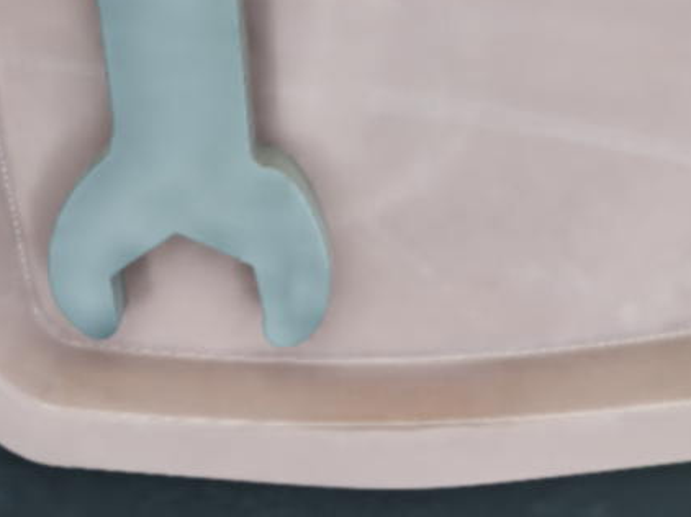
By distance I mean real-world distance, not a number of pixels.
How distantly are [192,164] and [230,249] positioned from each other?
0.01m

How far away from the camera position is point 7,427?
21.2 centimetres

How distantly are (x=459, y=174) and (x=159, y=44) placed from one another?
2.03 inches

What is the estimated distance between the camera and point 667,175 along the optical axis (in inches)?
7.96

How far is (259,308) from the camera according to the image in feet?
0.70

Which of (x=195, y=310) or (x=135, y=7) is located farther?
(x=195, y=310)

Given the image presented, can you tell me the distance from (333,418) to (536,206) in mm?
48

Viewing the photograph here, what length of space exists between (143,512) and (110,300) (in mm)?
52

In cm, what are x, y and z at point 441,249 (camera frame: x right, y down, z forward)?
(1.5, -0.1, 20.8)

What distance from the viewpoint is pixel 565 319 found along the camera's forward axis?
0.21m

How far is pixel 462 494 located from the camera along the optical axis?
0.23 meters

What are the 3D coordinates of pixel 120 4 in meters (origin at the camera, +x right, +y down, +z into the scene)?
(-0.032, -0.036, 0.182)

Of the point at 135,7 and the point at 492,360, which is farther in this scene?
the point at 492,360

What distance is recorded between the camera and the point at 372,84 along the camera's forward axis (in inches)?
7.74

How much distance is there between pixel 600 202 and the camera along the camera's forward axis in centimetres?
20.4

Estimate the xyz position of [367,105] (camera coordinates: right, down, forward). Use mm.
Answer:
(3, -24, 198)

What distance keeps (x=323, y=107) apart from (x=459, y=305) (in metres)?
0.04

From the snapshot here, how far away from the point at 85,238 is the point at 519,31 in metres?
0.07

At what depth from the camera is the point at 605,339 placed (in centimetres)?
21.4

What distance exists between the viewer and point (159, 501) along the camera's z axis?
23.3 cm
